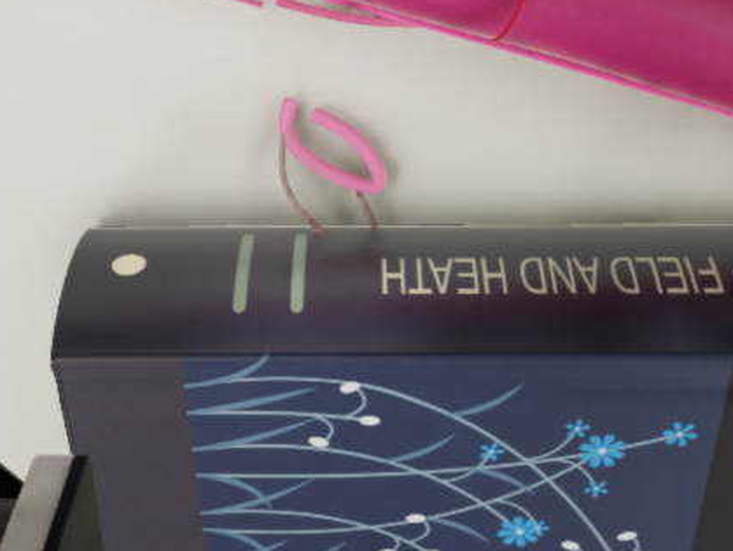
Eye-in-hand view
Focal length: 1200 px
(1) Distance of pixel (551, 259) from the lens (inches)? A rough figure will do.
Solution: 10
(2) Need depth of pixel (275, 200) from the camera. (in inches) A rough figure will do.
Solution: 11
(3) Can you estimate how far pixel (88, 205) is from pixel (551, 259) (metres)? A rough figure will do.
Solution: 0.11
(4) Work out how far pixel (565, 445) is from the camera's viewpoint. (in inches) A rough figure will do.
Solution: 10
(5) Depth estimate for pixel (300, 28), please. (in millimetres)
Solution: 251
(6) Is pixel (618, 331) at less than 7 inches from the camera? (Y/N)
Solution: N.
